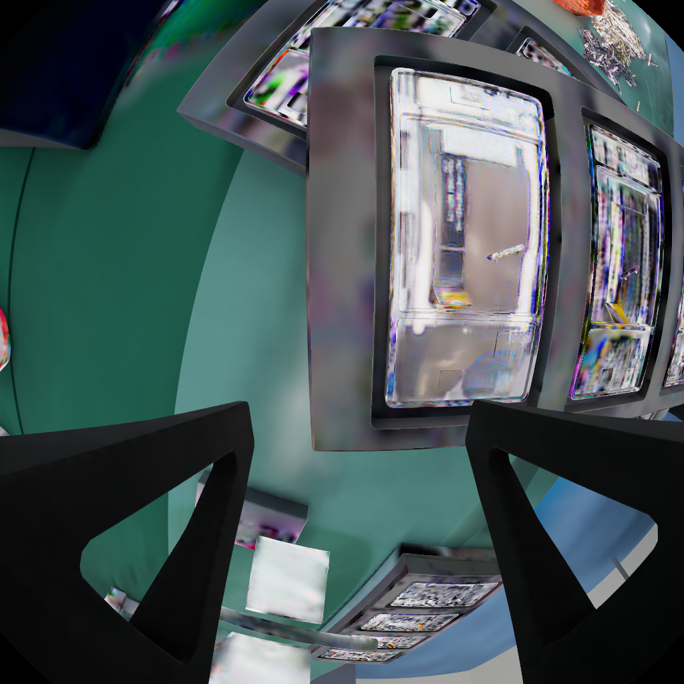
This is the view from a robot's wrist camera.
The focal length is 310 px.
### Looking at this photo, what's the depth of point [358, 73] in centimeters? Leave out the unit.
9.2

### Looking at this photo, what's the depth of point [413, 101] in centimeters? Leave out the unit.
9.9

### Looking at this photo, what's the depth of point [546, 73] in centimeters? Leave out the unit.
8.5

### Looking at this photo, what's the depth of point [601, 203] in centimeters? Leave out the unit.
10.9

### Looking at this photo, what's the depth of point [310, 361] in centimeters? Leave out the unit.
12.6

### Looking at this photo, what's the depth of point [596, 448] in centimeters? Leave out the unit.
3.2

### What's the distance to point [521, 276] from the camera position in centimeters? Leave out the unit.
12.1

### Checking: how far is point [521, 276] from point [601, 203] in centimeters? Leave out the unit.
7.0

